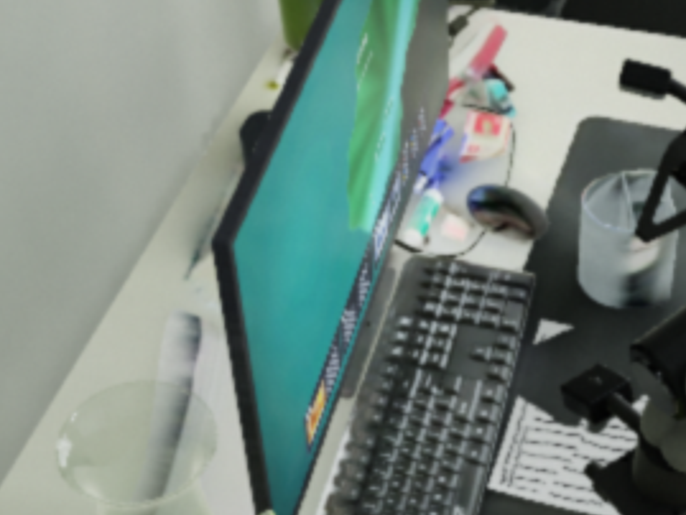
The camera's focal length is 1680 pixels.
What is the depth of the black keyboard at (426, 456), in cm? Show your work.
Physical size ≈ 13.4 cm
Edge pixels: (341, 436), (488, 471)
Apparent size = √((488 − 341)² + (471 − 436)²) = 151 px
Distance = focal length × physical size / apparent size = 1680 × 13.4 / 151 = 149.1 cm
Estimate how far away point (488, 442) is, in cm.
148.0
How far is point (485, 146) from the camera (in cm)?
176.3
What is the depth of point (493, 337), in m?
1.569
